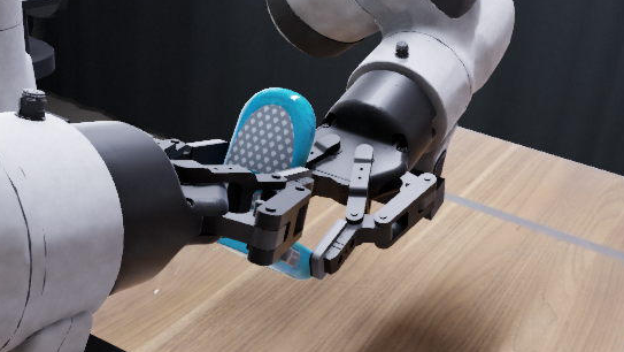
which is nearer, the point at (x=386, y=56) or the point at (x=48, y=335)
The point at (x=48, y=335)
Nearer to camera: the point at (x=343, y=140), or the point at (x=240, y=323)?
The point at (x=343, y=140)
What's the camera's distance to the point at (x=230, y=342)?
0.704 m
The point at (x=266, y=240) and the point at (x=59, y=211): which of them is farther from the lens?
The point at (x=266, y=240)
